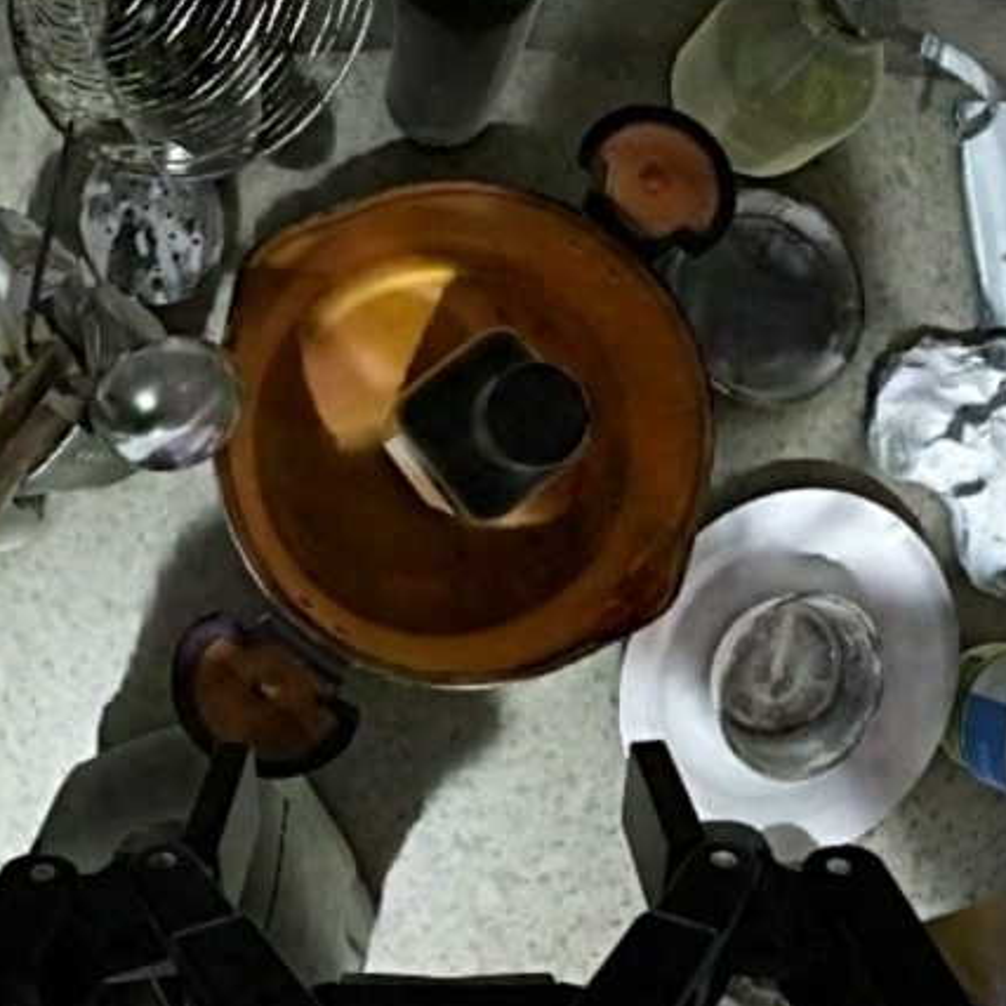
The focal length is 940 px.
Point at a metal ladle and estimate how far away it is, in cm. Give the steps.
Pixel: (156, 406)
Edge pixels: (99, 439), (239, 368)
Apparent size = sqrt((239 - 99)^2 + (439 - 368)^2) = 157 px
Actual size ≈ 5.8 cm
Distance from the camera = focal length * actual size / apparent size = 940 * 5.8 / 157 = 34.7 cm
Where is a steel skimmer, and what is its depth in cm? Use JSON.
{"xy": [118, 265], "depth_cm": 33.6}
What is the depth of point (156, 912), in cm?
12.1
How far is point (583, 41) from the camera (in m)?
0.54
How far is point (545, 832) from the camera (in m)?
0.53
